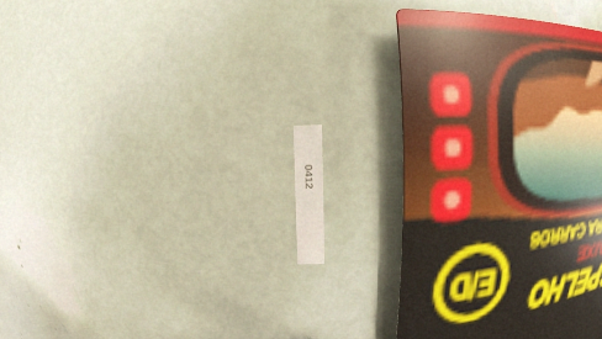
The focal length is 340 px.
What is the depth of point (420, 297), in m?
0.129
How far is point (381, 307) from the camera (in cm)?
14.8
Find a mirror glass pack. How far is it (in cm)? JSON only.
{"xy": [574, 237], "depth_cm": 12.7}
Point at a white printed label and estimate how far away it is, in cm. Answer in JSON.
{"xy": [307, 221], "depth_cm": 14.6}
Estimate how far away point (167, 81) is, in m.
0.145
